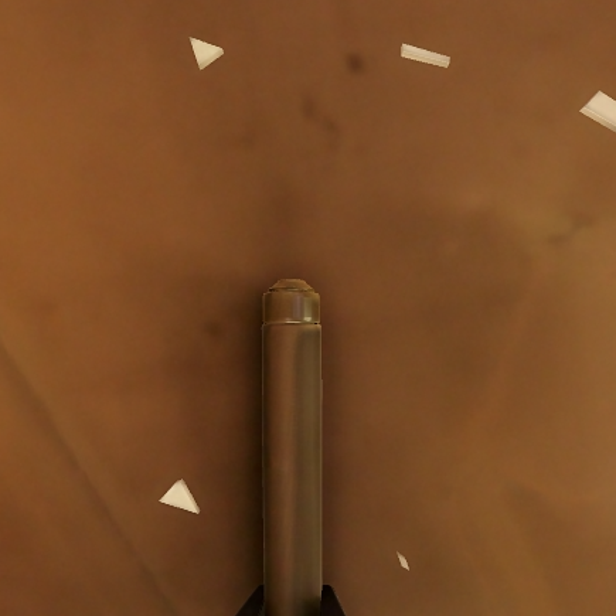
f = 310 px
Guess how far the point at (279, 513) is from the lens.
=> The image puts the point at (279, 513) at a depth of 62 mm.
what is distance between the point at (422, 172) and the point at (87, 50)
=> In the real scene, the point at (422, 172) and the point at (87, 50) are separated by 90 mm, point to point.
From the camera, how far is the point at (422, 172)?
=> Seen from the camera, the point at (422, 172) lies at a depth of 83 mm.
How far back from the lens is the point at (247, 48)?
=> The distance from the camera to the point at (247, 48) is 87 mm.
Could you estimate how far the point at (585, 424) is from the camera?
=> Relative to the camera, the point at (585, 424) sits at a depth of 76 mm.
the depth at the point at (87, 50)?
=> The point at (87, 50) sits 89 mm from the camera.
